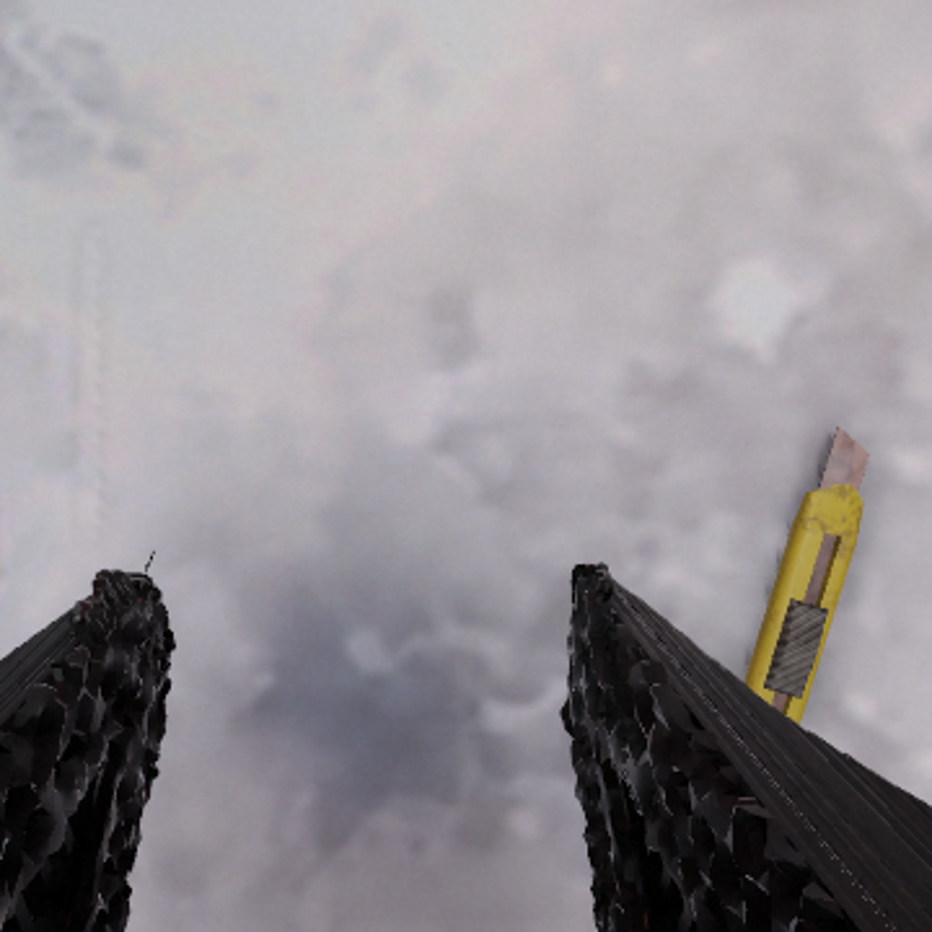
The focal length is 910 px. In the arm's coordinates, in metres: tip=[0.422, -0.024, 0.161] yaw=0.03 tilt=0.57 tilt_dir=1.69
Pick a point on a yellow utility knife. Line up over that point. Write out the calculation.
Yellow utility knife: at (801, 596)
Spot straight below the gripper: (402, 527)
Offset right in the picture ≈ 0.091 m
Offset up in the picture ≈ -0.015 m
Picture right, in the arm's axes = (cos(yaw), sin(yaw)) = (cos(0.03), sin(0.03)) = (1.000, 0.030)
Picture up, in the arm's axes = (-sin(yaw), cos(yaw)) = (-0.030, 1.000)
Move = offset right × picture right + offset up × picture up = 0.091 × (1.000, 0.030) + (-0.015) × (-0.030, 1.000) = (0.091, -0.012) m
Goal = tip + move = (0.422, -0.024) + (0.091, -0.012) = (0.513, -0.036) m
Distance to move = √(0.091² + (-0.012)²) = 0.092 m
Lined up before moving (within 0.02 m)? 0.092 ≥ 0.02, so no
